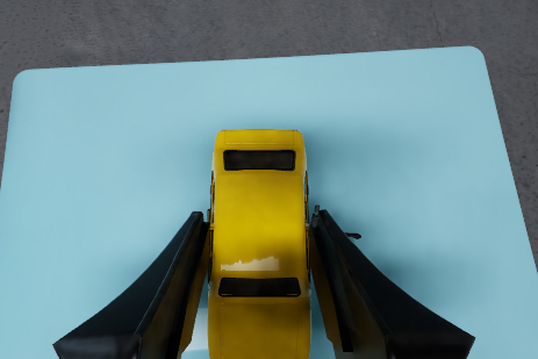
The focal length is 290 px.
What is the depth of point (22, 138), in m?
0.172
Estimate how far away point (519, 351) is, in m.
0.147
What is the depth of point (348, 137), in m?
0.171
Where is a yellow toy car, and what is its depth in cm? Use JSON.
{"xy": [275, 324], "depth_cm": 11.9}
